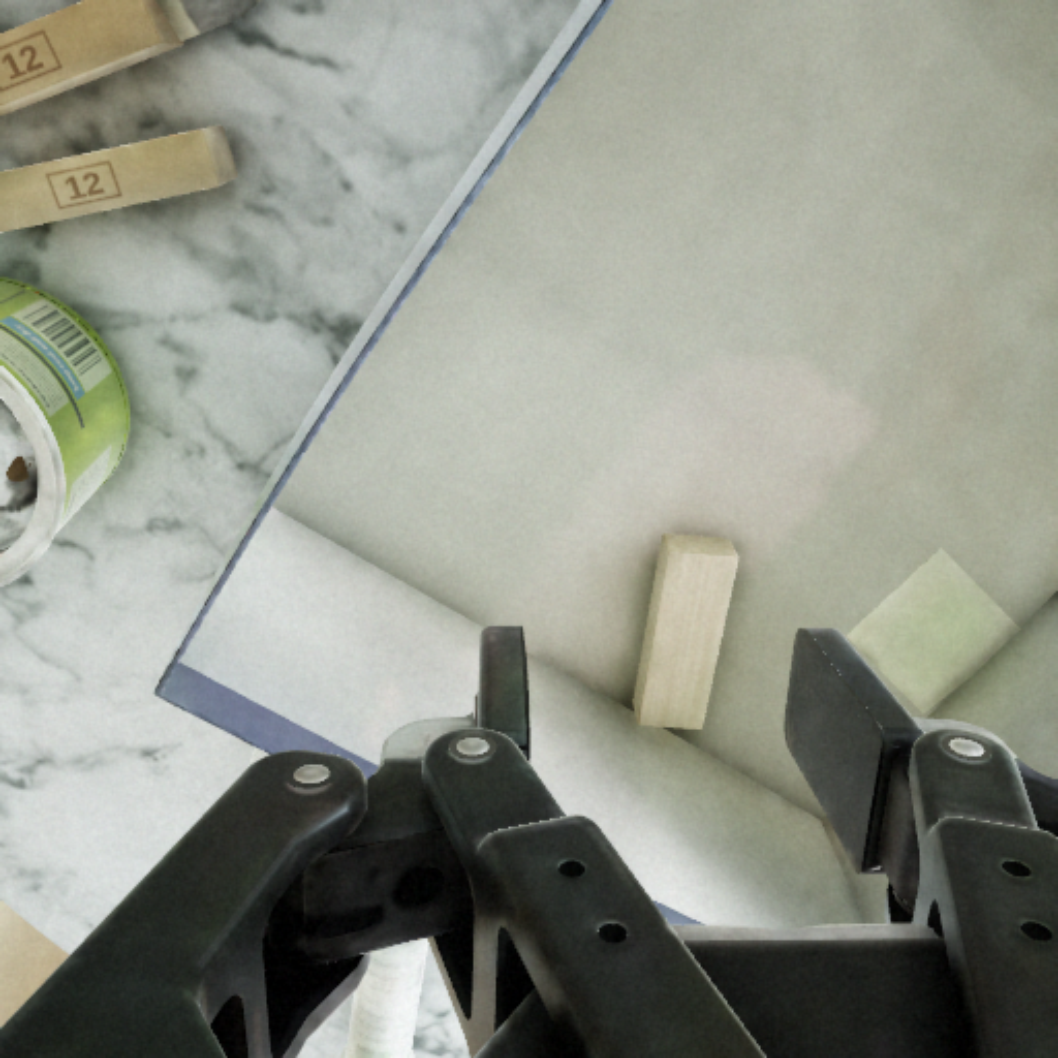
Jaw opening for the wooden block at 695,641 (metres)? A rough figure will do. Tell me briefly. 0.03 metres wide.
